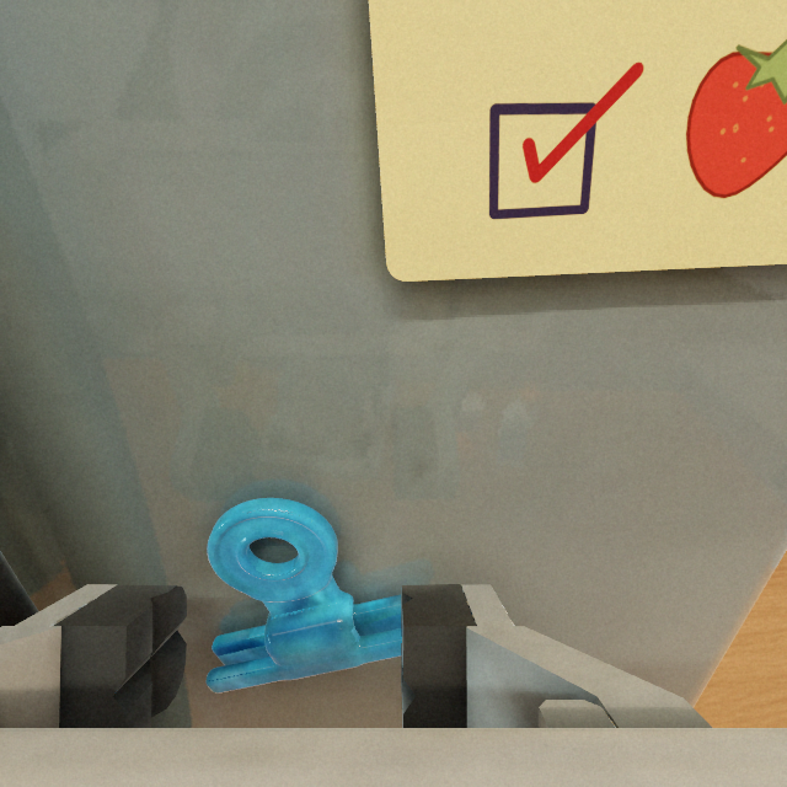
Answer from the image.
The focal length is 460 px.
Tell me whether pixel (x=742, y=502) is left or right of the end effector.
I'd say right.
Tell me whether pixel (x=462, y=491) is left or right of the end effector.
I'd say right.
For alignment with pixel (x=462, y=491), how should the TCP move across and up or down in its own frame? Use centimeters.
Move 2.9 centimeters right and 2.2 centimeters up.
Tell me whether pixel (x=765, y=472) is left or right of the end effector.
I'd say right.
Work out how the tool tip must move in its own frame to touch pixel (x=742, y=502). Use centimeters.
The gripper should go 8.5 centimeters right, 1.8 centimeters up and 1.2 centimeters forward.
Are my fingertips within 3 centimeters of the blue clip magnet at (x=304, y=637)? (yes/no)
yes
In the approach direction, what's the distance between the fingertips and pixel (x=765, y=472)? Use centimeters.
0.8 centimeters or so.
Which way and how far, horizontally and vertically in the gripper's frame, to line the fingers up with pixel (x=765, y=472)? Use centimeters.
Go 8.7 centimeters right and 2.5 centimeters up.
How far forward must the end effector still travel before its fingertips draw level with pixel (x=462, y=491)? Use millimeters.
6 millimeters.
